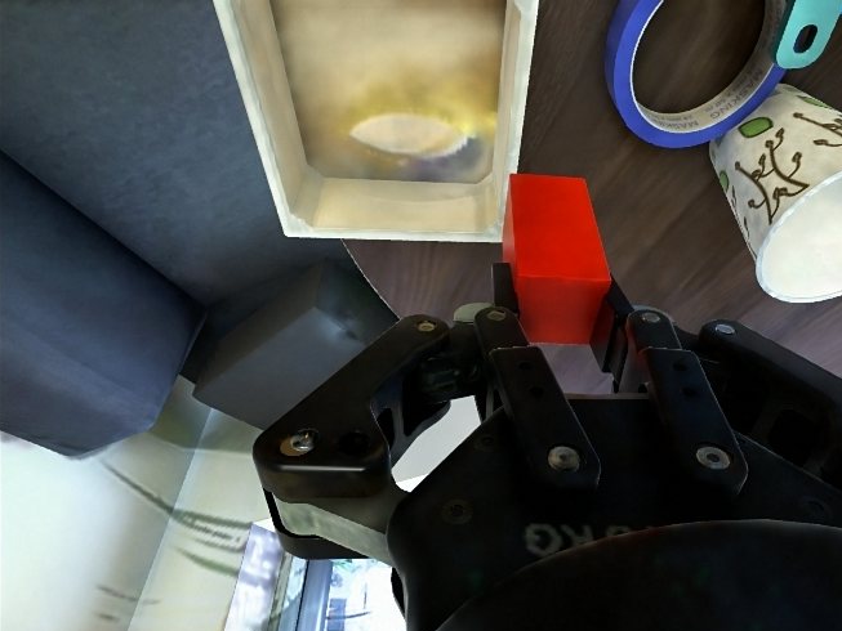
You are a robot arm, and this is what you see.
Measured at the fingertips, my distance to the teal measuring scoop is one hundred sixty-six millimetres.
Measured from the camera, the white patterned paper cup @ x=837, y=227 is two hundred eighty-six millimetres away.
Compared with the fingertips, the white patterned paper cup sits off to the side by one hundred ninety-two millimetres right.
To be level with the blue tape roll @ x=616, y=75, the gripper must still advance one hundred forty-one millimetres.
